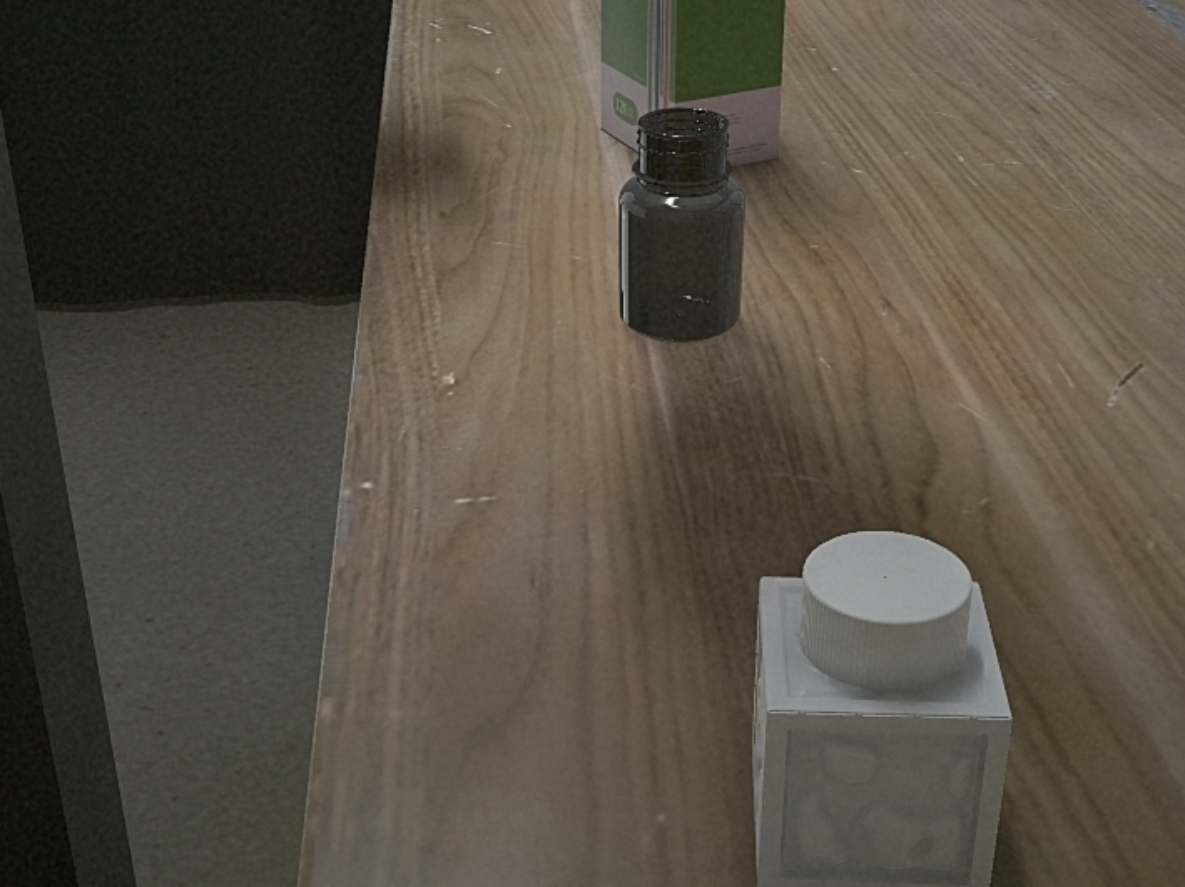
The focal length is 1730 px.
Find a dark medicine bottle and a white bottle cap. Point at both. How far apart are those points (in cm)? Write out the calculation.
Dark medicine bottle: at (661, 226), depth ≈ 62.0 cm
White bottle cap: at (884, 643), depth ≈ 36.9 cm
Difference in the image plane ≈ 12.1 cm
Depth difference = 62.0 - 36.9 = 25.1 cm
Distance = sqrt(difference in the image plane^2 + depth difference^2) = sqrt(12.1^2 + 25.1^2) = 27.9 cm
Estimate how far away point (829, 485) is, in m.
0.55
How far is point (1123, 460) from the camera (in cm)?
56.7
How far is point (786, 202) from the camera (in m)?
0.77
